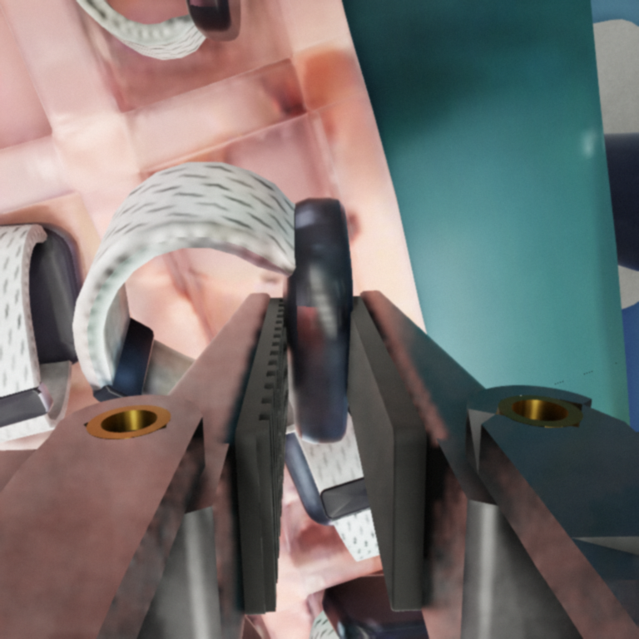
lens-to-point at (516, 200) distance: 23.6 cm
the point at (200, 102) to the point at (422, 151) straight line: 9.4 cm
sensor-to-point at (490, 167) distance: 23.0 cm
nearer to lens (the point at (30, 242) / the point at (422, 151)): the point at (30, 242)
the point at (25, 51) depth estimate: 16.1 cm
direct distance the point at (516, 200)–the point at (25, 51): 18.4 cm
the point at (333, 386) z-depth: 11.0 cm
